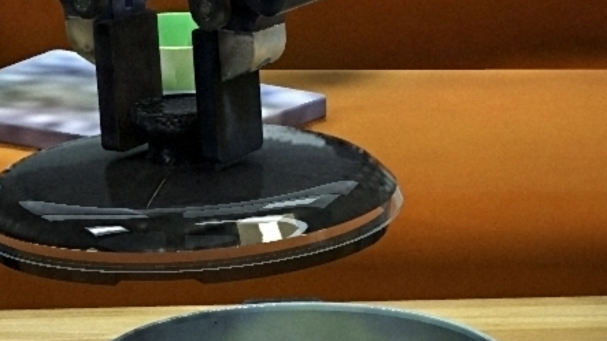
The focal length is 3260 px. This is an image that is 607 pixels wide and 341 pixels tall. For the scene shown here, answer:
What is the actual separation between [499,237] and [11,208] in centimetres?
181.6

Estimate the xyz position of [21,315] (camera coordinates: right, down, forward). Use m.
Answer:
(-0.105, 0.054, 1.209)

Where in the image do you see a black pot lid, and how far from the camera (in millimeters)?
(171, 204), 877 millimeters

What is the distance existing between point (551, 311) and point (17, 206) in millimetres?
359

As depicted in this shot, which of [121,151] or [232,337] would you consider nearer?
[121,151]

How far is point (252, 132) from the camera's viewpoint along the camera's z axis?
2.989ft

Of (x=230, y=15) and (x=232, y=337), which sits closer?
(x=230, y=15)

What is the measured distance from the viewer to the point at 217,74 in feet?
2.934

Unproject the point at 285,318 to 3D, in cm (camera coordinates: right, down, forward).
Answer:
(-0.6, 4.6, 101.4)

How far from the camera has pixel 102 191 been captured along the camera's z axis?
0.892m

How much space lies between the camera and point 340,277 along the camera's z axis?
8.846 ft

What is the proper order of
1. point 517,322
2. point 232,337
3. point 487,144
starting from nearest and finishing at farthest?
point 232,337
point 517,322
point 487,144

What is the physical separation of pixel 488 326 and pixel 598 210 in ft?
5.001

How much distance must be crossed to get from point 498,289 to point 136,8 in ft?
5.882

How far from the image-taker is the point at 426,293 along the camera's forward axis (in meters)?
2.698

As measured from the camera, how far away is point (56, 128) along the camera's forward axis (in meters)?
2.872

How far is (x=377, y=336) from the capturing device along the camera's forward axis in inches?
39.78

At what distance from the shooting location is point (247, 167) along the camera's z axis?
905 millimetres
